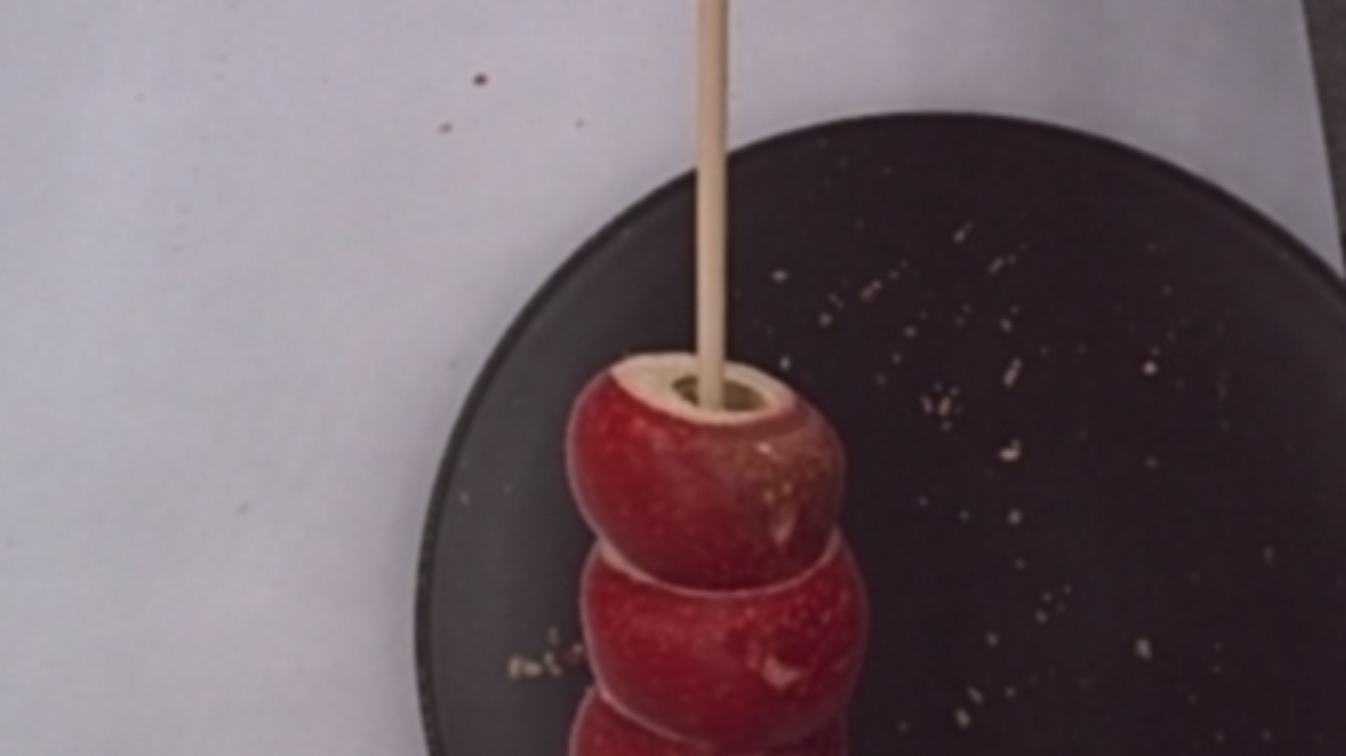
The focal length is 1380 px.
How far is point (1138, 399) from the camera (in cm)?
28.8
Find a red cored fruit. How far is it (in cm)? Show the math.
Location: (780, 650)
Edge pixels: (587, 646), (865, 633)
Size in pixels = √((865 − 587)² + (646 − 633)²) = 278 px
Real size ≈ 2.9 cm
Distance from the camera = focal length × real size / size in pixels = 1380 × 2.9 / 278 = 14.4 cm
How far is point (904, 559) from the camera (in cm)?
27.9
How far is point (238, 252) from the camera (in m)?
0.314
